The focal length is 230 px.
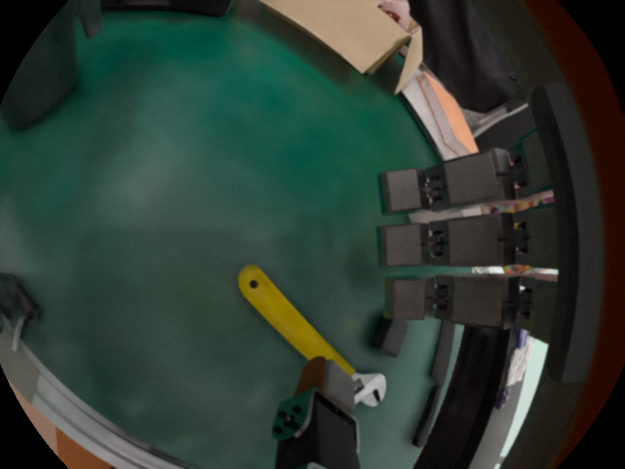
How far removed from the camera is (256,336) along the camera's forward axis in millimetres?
171

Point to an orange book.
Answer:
(453, 129)

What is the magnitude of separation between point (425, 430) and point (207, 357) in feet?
0.970

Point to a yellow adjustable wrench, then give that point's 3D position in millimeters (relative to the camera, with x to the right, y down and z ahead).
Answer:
[281, 315], at (-24, 65, 177)

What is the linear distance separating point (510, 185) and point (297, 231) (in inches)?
6.87

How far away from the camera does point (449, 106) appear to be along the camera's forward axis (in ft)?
1.500

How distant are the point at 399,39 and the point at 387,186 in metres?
0.303

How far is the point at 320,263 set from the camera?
0.217m

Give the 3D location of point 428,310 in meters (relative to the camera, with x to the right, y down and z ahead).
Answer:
(0.079, 0.052, 0.139)

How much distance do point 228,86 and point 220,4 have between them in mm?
186

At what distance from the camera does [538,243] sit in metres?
0.075

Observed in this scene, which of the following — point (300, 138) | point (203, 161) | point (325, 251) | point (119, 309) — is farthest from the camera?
point (300, 138)

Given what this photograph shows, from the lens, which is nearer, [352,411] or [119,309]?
[119,309]

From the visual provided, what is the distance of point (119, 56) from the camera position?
15.0cm

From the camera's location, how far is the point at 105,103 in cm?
14.1

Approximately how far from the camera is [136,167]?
15.2cm

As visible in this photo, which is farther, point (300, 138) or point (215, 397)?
point (300, 138)

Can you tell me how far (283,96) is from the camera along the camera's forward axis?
0.250m

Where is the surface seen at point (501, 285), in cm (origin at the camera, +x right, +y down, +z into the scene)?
(10.6, 2.8, 9.8)
